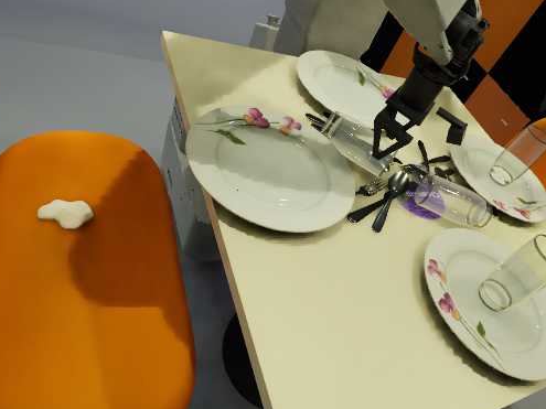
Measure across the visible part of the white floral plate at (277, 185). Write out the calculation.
Real span ≈ 26.8 cm
Edges: (190, 129), (350, 208)
Span in the image = sqrt((350 - 190)^2 + (208 - 129)^2) = 178 px
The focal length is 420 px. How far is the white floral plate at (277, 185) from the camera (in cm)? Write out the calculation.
Depth = focal length * real span / span in the image = 420 * 26.8 / 178 = 63.2 cm
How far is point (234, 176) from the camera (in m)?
0.614
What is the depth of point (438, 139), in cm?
99.0
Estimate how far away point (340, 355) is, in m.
0.511
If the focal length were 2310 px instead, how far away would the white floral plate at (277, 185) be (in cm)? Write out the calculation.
Depth = focal length * real span / span in the image = 2310 * 26.8 / 178 = 347.8 cm
